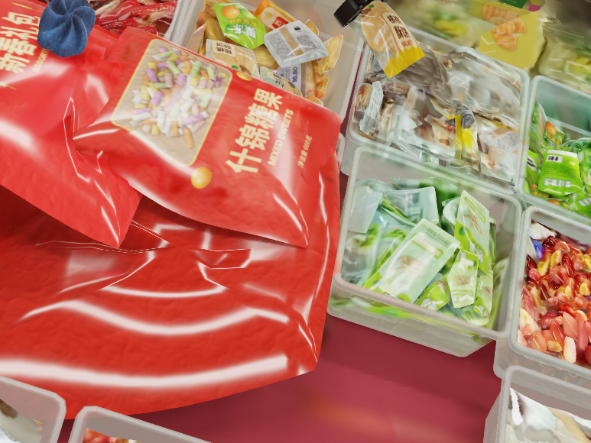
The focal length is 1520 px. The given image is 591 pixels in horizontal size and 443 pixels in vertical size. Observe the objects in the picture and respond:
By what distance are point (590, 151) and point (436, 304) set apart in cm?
50.2

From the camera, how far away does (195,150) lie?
2.25 m

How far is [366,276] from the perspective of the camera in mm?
2380

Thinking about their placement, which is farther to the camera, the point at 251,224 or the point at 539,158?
the point at 539,158

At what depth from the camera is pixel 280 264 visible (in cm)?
222.7

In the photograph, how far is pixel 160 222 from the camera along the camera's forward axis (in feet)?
7.30

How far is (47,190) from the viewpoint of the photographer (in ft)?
6.89

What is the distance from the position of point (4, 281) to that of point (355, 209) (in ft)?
1.96

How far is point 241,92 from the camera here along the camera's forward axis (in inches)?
92.22

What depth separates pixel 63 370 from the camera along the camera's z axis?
2094 millimetres

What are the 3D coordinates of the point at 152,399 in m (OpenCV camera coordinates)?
(-0.198, 0.248, 2.104)

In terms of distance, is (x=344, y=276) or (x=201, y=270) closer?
(x=201, y=270)

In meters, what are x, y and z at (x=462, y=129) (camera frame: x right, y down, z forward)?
(0.277, -0.153, 2.513)

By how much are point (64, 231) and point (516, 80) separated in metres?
0.89

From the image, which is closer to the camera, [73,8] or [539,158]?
[73,8]

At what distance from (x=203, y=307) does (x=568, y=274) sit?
637mm

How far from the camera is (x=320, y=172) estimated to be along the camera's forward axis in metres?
2.33
